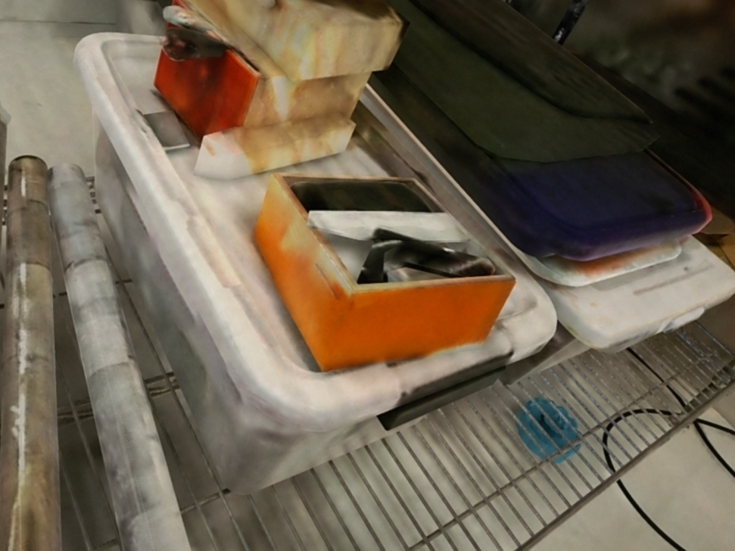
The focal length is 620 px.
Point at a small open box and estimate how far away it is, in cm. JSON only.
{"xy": [372, 318], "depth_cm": 37.2}
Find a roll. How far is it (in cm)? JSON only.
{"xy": [24, 374], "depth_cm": 44.9}
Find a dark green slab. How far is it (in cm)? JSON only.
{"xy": [481, 105], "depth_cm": 61.0}
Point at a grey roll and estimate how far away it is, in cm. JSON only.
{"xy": [103, 322], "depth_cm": 50.2}
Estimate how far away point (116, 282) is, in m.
0.618
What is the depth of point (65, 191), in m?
0.601
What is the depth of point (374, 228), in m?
0.418
